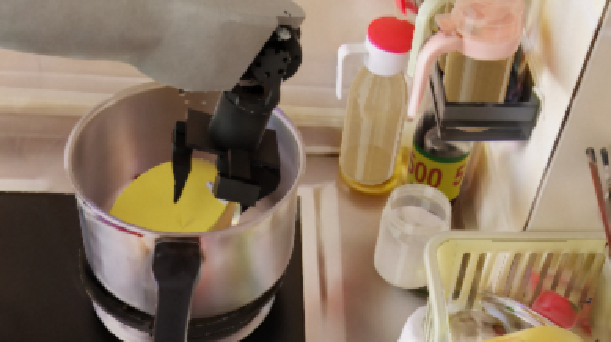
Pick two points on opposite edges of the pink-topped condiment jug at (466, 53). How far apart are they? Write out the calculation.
True size ≈ 9.8 cm
Opposite edges: (422, 42), (511, 66)
Apparent size = √((511 - 422)² + (66 - 42)²) = 92 px
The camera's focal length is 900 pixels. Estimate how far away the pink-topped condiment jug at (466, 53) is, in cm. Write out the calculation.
Distance from the camera = focal length × true size / apparent size = 900 × 9.8 / 92 = 95.9 cm
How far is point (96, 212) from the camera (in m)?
0.897
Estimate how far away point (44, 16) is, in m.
0.668
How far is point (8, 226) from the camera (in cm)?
116.1
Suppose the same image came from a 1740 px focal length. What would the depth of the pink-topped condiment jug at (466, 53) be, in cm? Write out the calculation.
Distance from the camera = focal length × true size / apparent size = 1740 × 9.8 / 92 = 185.3 cm
